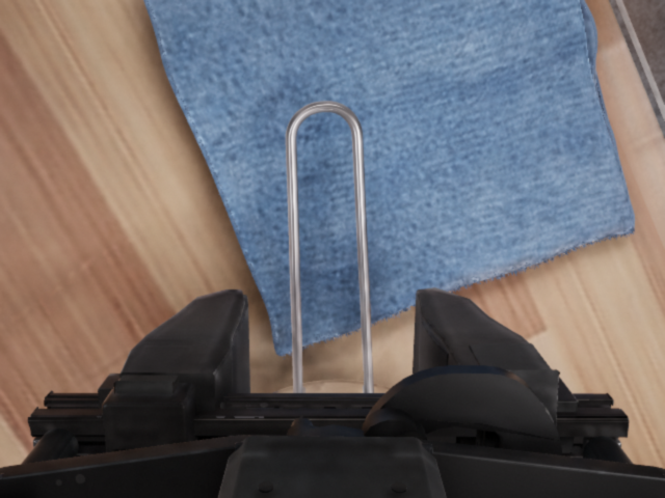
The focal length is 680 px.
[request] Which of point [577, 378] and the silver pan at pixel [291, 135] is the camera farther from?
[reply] point [577, 378]
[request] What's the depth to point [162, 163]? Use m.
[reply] 0.180m
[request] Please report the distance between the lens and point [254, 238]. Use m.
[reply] 0.172m
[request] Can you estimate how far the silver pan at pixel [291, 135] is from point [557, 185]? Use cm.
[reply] 7.2cm
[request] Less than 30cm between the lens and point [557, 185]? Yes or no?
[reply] yes
